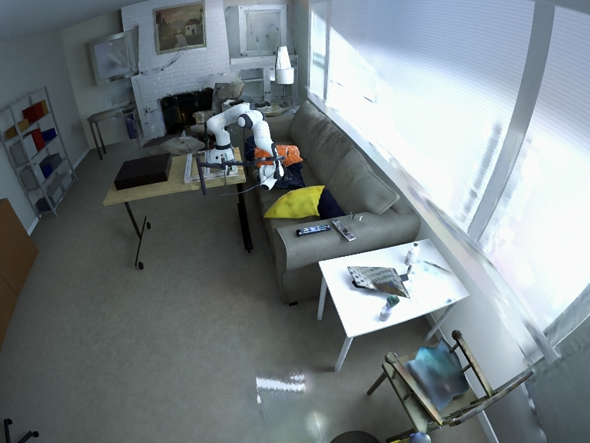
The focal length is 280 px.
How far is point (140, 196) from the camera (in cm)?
189.7
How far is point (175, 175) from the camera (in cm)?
210.8
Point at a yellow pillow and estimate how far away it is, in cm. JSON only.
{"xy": [297, 201], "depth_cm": 205.9}
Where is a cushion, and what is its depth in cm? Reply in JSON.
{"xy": [308, 132], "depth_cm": 276.5}
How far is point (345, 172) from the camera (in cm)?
206.0
